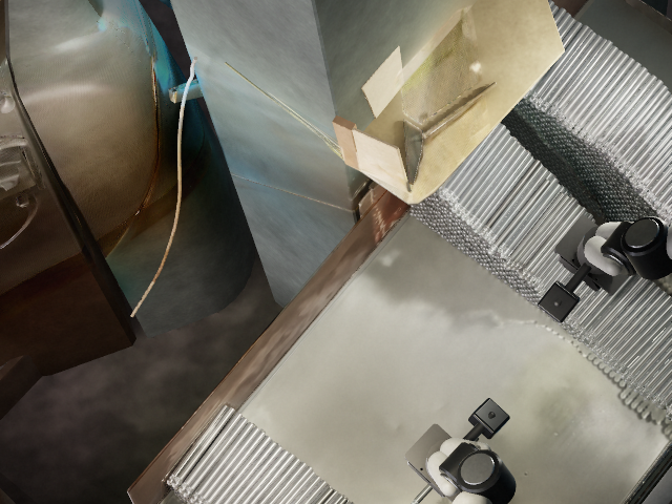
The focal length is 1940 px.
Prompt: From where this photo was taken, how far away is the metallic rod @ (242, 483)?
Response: 2.78 metres

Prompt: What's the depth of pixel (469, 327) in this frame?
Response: 2.96 metres

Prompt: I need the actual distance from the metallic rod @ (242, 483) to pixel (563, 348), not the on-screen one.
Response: 0.54 metres

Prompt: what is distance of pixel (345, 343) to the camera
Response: 2.96 metres

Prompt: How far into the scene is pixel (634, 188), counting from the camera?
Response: 2.83 metres

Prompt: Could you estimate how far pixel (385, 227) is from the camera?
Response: 2.96 metres

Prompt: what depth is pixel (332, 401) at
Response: 2.93 metres

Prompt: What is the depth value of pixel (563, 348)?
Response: 2.94 metres

